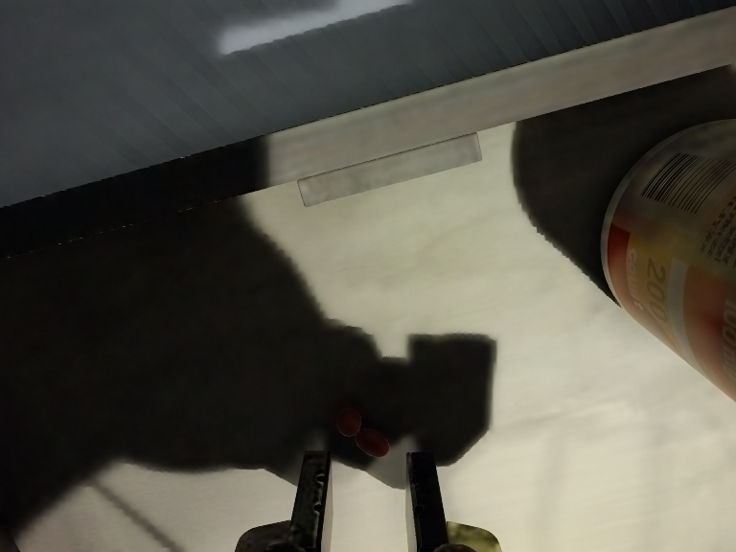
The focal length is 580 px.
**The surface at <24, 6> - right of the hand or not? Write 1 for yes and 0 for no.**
0

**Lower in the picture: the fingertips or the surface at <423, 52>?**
In the picture, the fingertips appear lower than the surface at <423, 52>.

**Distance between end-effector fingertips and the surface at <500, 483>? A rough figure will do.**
4 centimetres.

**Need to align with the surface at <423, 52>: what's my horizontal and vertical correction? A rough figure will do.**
1 centimetre right, 11 centimetres up.

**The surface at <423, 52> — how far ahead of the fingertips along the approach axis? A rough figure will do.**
1 centimetre.

